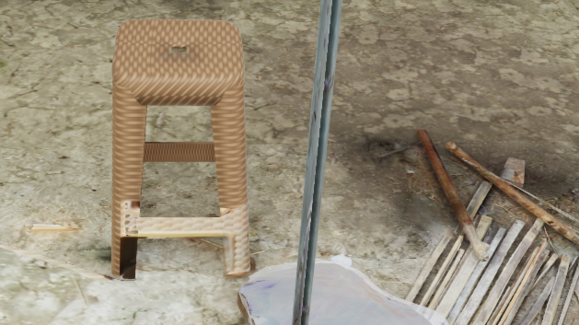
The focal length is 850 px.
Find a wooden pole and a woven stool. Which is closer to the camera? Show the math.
Wooden pole: pixel (567, 231), depth: about 183.6 cm
Woven stool: pixel (208, 61), depth: about 152.2 cm
Depths: 152.2 < 183.6
Closer: woven stool
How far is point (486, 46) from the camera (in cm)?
259.2
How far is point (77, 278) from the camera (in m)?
1.709
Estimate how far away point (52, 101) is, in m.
2.235
